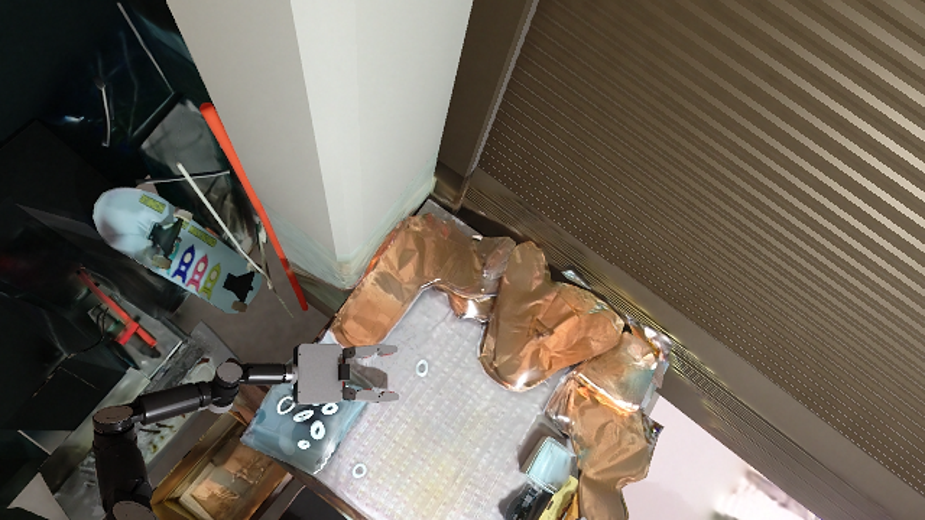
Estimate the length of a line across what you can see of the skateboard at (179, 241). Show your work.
Real span: about 20.6 cm
Edges: (160, 275), (192, 219)
Apparent span = sqrt((192 - 160)^2 + (275 - 219)^2) = 64 px
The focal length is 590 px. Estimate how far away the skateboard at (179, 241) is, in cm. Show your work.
Depth = focal length * real span / apparent span = 590 * 20.6 / 64 = 189.9 cm
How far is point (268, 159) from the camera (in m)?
1.11
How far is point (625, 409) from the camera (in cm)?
166.6
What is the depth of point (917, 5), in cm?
67.4
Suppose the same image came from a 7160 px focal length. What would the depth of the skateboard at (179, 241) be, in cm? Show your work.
Depth = focal length * real span / apparent span = 7160 * 20.6 / 64 = 2304.6 cm
